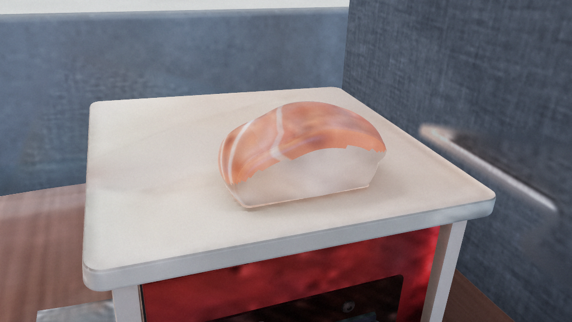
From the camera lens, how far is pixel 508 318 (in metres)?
0.254

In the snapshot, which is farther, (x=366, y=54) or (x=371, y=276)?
(x=366, y=54)

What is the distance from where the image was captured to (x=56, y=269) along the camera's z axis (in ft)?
0.909

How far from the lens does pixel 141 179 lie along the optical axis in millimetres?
175

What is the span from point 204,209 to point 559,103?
0.580ft

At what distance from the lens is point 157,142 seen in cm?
20.6

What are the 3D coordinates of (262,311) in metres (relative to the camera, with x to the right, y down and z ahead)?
(-0.008, 0.052, 0.164)

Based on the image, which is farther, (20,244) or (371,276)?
(20,244)

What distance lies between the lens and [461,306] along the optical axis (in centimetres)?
26.1

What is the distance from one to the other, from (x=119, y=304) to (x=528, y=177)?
0.685 ft

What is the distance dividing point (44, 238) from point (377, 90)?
260 millimetres

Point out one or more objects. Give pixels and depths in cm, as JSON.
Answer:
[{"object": "orange pink toy", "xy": [298, 160], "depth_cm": 15.6}]

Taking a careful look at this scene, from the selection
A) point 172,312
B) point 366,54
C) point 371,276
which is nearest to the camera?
point 172,312

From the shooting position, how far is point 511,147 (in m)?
0.255

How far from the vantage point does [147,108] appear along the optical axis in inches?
9.56

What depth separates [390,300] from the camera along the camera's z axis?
0.611 feet

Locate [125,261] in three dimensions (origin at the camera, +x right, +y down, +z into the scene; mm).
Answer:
(-45, 28, 133)

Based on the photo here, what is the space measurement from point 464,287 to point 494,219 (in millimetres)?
43
